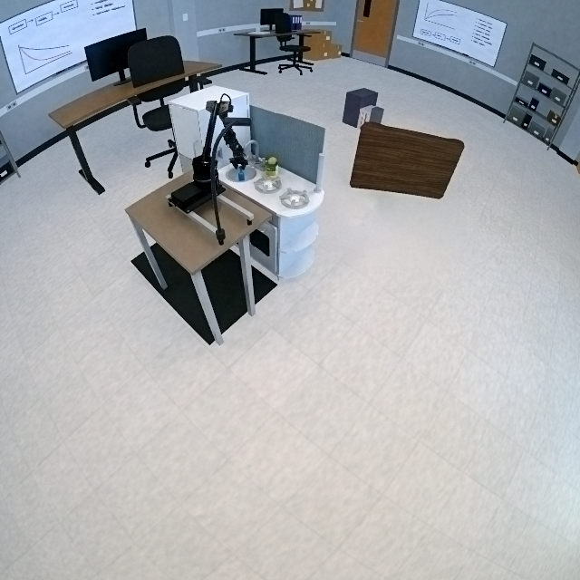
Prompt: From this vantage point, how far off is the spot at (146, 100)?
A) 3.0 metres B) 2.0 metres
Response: B

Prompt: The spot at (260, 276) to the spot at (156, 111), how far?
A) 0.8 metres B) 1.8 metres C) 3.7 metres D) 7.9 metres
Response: B

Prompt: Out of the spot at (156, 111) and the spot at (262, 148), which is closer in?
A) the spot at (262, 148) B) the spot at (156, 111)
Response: A

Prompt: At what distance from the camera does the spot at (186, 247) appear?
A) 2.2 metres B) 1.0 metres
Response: B

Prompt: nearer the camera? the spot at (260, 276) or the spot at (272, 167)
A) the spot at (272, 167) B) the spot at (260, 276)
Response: A

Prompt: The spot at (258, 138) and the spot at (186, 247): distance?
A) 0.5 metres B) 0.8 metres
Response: B

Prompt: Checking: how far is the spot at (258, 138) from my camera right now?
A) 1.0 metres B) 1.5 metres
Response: B

